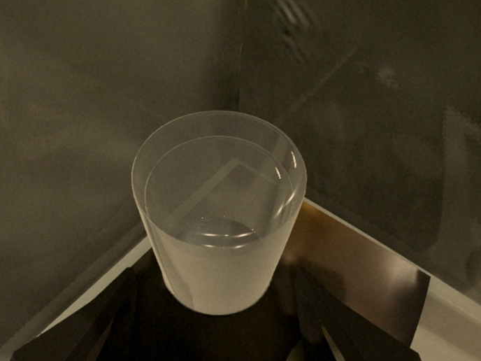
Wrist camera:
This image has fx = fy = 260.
Question: Aligning with the spot at pixel (101,219). Lateral correction? Vertical correction?
A. left by 6.6 cm; up by 1.6 cm
B. right by 6.6 cm; up by 1.6 cm
Answer: A

Question: From the end effector's own viewpoint, up or down to point at the spot at pixel (414,89)?
A. up
B. down
Answer: A

Question: What is the spot at pixel (326,68)'s position relative to the fingertips, in the tool frame?
A. left by 6.4 cm; down by 9.3 cm; forward by 6.6 cm
B. right by 6.4 cm; up by 9.3 cm; forward by 6.6 cm
C. left by 6.4 cm; up by 9.3 cm; forward by 6.6 cm
D. right by 6.4 cm; down by 9.3 cm; forward by 6.6 cm
Answer: B

Question: Checking: how far is the spot at pixel (101,219) from my camera right now?
A. 29.2 cm
B. 13.9 cm
Answer: B

